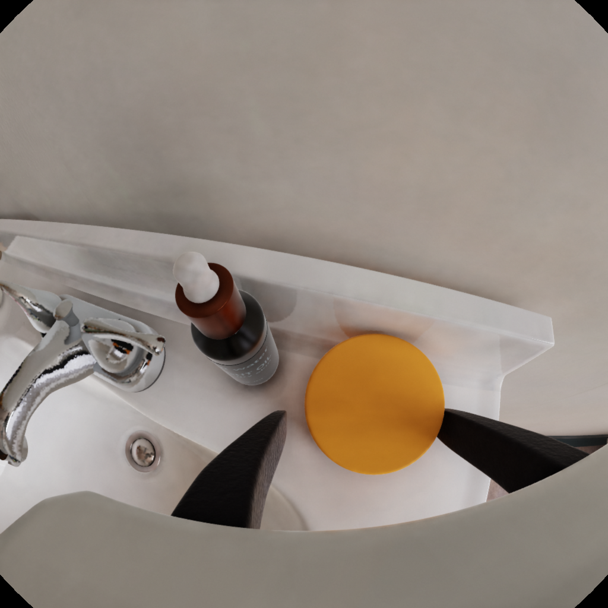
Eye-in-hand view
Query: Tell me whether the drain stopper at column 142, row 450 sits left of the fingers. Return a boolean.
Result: True
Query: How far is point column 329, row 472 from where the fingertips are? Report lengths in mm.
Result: 44 mm
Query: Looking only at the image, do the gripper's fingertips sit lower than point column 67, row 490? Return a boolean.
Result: False
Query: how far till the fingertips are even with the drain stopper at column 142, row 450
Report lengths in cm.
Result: 12 cm
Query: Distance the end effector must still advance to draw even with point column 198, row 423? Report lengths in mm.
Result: 23 mm
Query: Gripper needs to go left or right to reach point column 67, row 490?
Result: Left
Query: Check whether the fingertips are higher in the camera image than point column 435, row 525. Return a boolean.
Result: True
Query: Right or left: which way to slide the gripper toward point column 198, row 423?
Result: Left
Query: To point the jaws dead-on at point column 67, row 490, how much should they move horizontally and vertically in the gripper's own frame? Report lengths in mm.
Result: Left: 339 mm, down: 177 mm
